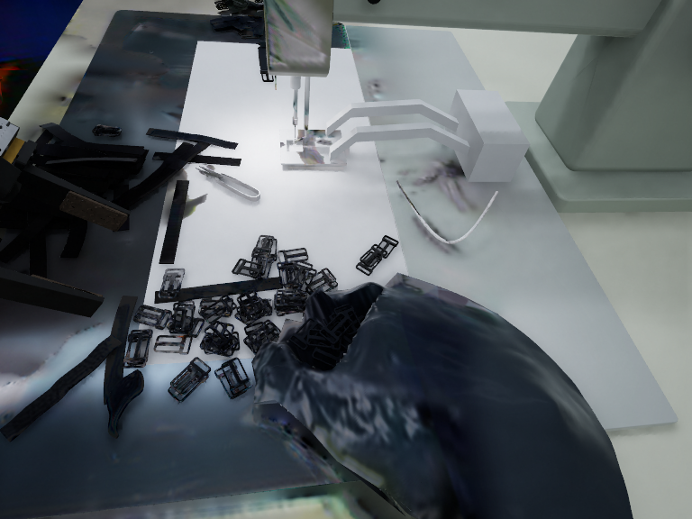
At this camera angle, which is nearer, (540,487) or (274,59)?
(540,487)

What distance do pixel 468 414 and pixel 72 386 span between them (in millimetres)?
358

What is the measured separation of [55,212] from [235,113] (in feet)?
1.02

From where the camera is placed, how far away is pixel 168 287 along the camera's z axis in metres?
0.47

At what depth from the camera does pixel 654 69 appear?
0.53m

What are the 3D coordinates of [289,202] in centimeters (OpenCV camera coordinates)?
(-7.7, -7.8, 57.6)

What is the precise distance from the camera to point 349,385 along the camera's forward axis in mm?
372

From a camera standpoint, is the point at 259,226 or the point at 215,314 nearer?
the point at 215,314

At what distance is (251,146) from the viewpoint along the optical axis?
64.2 cm

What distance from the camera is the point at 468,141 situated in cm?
63.5

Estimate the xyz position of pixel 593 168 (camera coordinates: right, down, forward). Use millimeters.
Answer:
(381, -141, 647)

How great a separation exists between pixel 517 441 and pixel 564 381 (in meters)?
0.12

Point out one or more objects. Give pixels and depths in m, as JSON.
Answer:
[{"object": "white sheet", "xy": [355, 200], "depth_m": 0.592}, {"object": "black clip", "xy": [177, 386], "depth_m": 0.400}, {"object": "black strap", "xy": [97, 356], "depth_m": 0.412}]

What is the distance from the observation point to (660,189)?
650 millimetres

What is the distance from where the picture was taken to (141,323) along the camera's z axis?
0.44m

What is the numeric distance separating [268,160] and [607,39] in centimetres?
49.7

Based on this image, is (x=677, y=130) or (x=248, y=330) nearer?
(x=248, y=330)

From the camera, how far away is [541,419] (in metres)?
0.32
